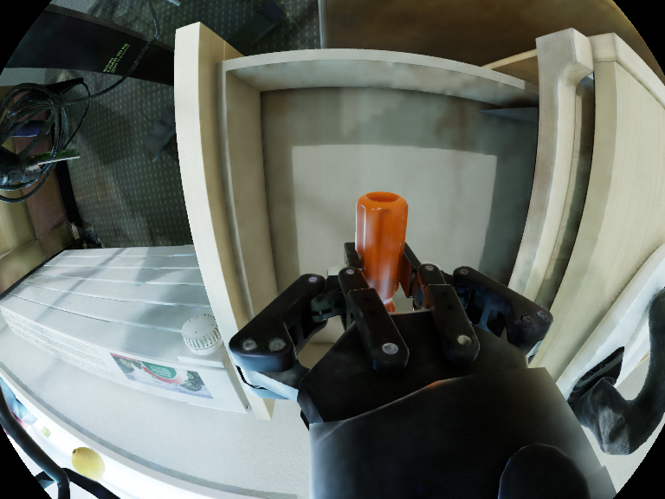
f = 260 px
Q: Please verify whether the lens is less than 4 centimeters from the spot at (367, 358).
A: No
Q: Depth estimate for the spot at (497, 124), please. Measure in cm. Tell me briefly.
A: Maybe 22.6 centimeters.
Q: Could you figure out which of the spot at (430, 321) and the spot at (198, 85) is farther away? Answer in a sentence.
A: It would be the spot at (198, 85).
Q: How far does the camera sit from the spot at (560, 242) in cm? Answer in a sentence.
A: I'd say 13.6 centimeters.
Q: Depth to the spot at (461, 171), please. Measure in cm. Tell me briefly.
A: Close to 25.1 centimeters.
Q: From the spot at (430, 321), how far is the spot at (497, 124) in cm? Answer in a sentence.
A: They're about 26.1 centimeters apart.
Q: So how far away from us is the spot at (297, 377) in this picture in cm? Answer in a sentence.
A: It's about 7.9 centimeters away.
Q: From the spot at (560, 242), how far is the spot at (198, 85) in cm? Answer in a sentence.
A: They're about 26.2 centimeters apart.
